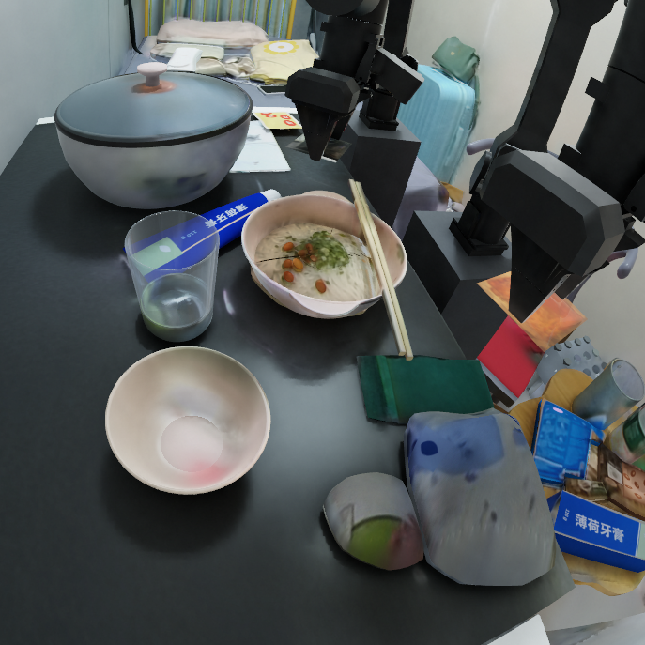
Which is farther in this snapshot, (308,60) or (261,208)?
(308,60)

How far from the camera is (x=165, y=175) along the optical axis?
37.9 centimetres

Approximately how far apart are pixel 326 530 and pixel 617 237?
24.9cm

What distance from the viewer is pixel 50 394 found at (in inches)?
10.90

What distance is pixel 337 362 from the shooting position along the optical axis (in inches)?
14.25

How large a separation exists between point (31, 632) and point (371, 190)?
85.0cm

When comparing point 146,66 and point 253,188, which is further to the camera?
point 253,188

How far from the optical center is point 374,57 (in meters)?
0.340

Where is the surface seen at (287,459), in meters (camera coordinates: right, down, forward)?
(-0.024, 0.103, 0.295)

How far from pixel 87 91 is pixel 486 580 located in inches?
24.87

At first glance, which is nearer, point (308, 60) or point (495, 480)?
point (495, 480)

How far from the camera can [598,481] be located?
0.484m

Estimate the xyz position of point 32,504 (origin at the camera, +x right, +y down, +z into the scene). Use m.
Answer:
(-0.199, 0.138, 0.220)

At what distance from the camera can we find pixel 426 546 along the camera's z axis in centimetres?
25.5

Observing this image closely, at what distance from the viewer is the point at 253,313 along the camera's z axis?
379mm

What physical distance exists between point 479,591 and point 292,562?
14.2 cm

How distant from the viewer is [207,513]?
256 mm
